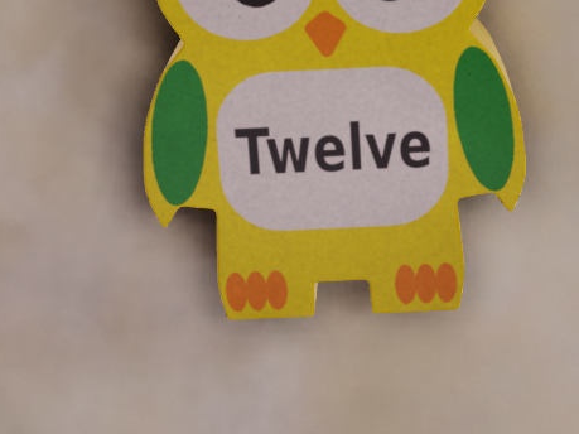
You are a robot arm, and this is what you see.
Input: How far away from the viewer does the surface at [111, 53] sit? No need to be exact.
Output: Approximately 0.23 m
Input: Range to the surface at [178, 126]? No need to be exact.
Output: Approximately 0.21 m
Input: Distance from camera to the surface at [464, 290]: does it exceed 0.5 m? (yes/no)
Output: No
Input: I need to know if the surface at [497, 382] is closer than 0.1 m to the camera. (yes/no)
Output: No
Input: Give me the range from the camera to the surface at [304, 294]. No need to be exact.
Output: Approximately 0.22 m
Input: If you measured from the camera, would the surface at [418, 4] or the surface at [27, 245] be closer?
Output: The surface at [418, 4]
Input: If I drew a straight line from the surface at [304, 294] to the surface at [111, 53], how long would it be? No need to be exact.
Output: Approximately 0.05 m
